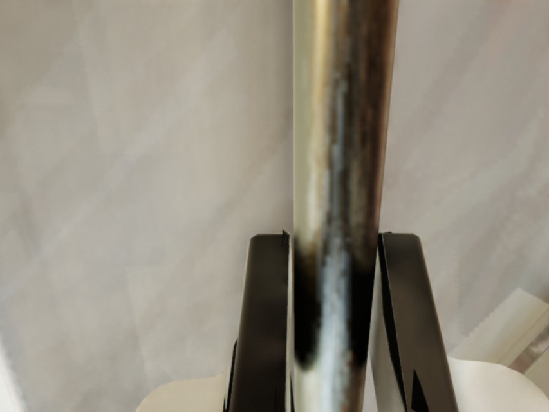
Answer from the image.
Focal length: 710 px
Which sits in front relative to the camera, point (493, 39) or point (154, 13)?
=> point (154, 13)
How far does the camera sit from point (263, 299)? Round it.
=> 4 inches
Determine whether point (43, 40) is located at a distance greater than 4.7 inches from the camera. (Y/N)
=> N
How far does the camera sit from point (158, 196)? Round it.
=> 4 inches
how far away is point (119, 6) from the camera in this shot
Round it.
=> 4 inches
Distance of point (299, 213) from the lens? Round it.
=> 4 inches
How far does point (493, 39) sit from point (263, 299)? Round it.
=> 4 inches
